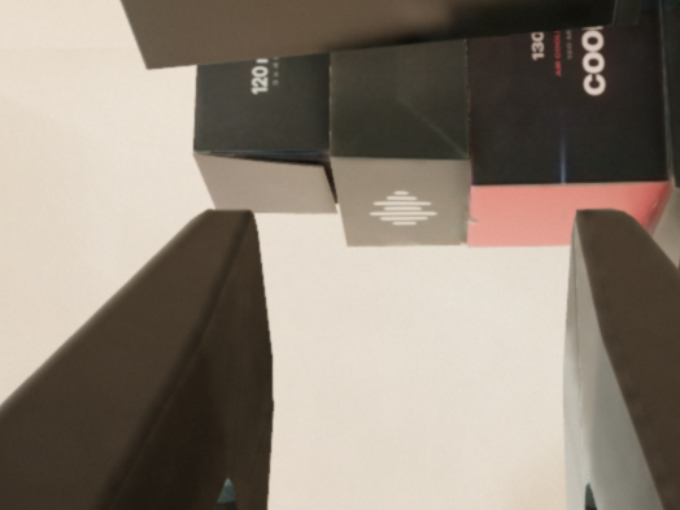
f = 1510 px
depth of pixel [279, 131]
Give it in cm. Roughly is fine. 108 centimetres.
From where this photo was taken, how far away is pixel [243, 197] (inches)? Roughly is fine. 46 inches.
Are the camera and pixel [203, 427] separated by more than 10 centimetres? No.
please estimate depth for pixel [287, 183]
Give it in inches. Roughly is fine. 44 inches.
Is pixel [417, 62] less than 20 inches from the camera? No.
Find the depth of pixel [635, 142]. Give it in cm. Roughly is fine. 102 centimetres.
